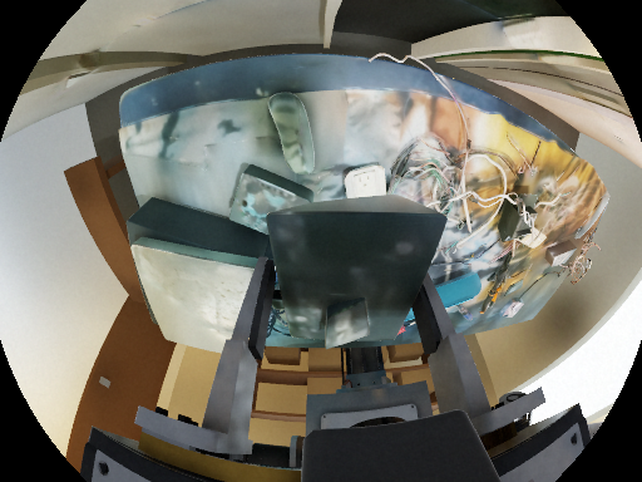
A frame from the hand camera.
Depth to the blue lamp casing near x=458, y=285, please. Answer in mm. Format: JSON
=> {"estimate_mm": 435}
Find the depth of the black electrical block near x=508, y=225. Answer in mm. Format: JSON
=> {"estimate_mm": 344}
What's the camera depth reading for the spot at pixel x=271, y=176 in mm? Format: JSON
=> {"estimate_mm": 322}
